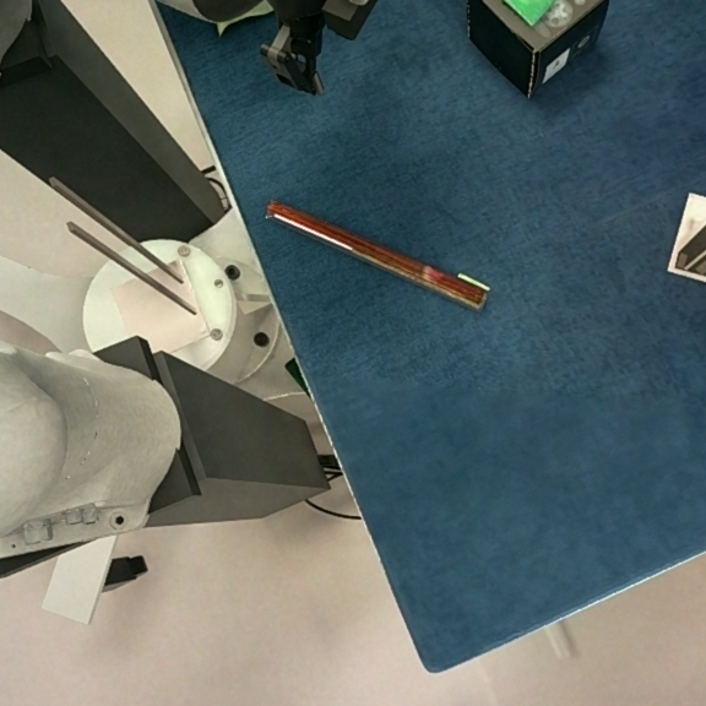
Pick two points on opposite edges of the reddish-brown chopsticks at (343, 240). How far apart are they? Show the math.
Actual size ≈ 24.7 cm
Edges: (268, 206), (483, 303)
Size in pixels = √((483 - 268)² + (303 - 206)²) = 236 px
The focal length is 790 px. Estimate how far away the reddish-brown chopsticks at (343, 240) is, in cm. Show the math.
Distance from the camera = focal length × actual size / size in pixels = 790 × 24.7 / 236 = 82.7 cm
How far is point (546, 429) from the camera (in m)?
0.793
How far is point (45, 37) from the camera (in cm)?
87.7
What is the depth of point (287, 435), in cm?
128.0
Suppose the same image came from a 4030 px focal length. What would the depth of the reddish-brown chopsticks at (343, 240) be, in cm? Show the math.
Distance from the camera = focal length × actual size / size in pixels = 4030 × 24.7 / 236 = 421.8 cm
